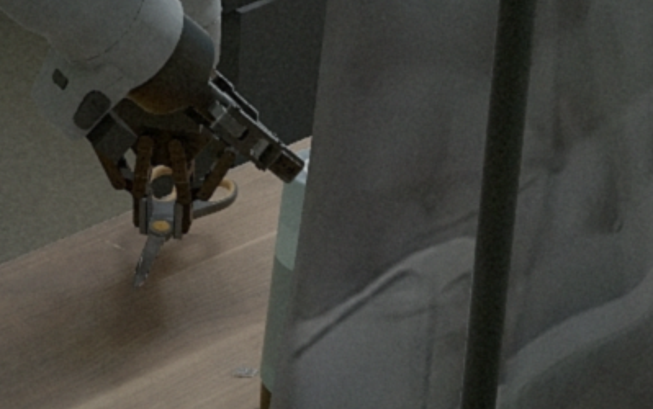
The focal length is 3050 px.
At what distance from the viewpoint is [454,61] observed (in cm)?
179.1

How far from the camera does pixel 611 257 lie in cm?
199.6

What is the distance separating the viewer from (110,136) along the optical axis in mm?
2243

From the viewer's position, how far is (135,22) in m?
2.207

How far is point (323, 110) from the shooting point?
1739 millimetres

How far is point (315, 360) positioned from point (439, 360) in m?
0.111

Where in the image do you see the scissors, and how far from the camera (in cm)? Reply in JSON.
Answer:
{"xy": [153, 249], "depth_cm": 264.9}

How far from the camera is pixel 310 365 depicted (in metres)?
1.843

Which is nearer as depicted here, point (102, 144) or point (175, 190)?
point (102, 144)

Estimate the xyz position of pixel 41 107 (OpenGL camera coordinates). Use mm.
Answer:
(-211, 72, -2264)

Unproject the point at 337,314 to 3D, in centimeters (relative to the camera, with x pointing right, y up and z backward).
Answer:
(0.7, -6.7, -183.9)

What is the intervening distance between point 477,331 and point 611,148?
8.18 inches

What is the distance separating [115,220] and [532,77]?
0.987 m

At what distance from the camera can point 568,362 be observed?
201.8 cm

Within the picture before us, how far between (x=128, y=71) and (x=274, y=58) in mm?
995

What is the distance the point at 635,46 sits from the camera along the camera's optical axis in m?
1.955

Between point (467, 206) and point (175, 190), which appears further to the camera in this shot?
point (175, 190)

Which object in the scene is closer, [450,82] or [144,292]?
[450,82]
